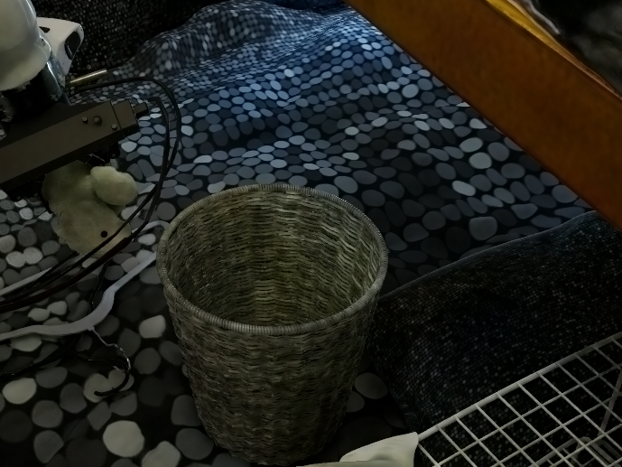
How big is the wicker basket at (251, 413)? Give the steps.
Real span ≈ 35.2 cm
Edge pixels: (217, 447), (293, 185)
Span in pixels = √((293 - 217)² + (447 - 185)²) = 273 px
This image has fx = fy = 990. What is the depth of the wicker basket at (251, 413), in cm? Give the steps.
Depth = focal length × real span / span in pixels = 990 × 35.2 / 273 = 127.6 cm
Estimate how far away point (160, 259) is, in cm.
116.8
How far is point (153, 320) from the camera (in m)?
1.42
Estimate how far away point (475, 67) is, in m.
0.79
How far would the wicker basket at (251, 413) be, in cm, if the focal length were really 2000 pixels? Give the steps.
Depth = focal length × real span / span in pixels = 2000 × 35.2 / 273 = 257.9 cm
